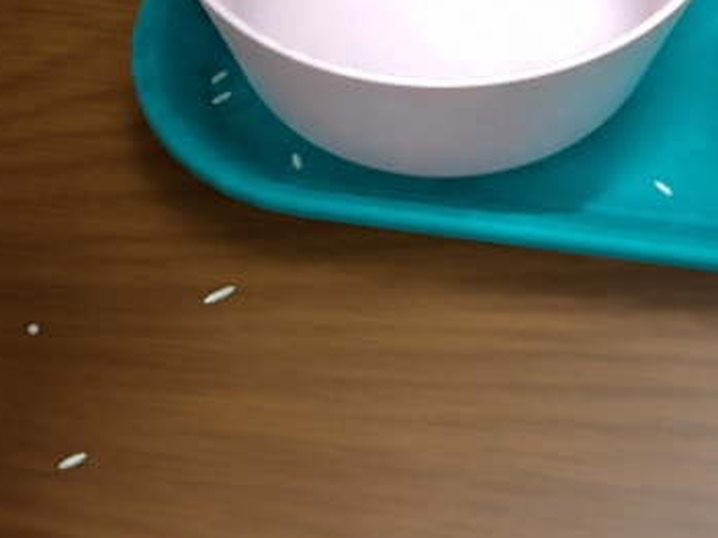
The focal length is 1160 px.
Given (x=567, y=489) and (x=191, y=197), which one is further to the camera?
(x=191, y=197)

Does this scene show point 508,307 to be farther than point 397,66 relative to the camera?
No

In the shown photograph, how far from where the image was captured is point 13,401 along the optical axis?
0.798 ft

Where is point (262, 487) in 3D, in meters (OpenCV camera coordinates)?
(-0.019, 0.043, 0.230)

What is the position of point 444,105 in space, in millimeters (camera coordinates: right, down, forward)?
(16, -31, 215)

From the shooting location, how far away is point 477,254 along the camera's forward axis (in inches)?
10.03

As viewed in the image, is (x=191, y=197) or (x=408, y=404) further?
(x=191, y=197)

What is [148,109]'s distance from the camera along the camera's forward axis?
256 millimetres

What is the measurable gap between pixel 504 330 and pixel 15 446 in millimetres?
103

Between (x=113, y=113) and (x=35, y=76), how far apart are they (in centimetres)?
2.5

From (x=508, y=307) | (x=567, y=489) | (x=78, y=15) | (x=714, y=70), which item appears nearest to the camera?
(x=567, y=489)

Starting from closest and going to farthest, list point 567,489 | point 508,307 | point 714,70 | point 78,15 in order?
point 567,489 → point 508,307 → point 714,70 → point 78,15

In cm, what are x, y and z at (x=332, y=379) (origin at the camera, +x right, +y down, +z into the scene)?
(-0.5, 2.3, 24.1)

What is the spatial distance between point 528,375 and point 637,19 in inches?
3.62

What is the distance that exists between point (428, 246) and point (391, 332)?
23 millimetres

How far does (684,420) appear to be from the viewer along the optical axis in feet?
0.761

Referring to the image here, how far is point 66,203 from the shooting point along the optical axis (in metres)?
0.269

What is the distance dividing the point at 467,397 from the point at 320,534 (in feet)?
0.133

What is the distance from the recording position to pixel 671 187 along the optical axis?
25.4cm

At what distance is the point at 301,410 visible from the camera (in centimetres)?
23.8

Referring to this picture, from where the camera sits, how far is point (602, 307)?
9.69 inches

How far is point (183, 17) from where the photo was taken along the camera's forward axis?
27.7 centimetres

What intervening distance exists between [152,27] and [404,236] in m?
0.077
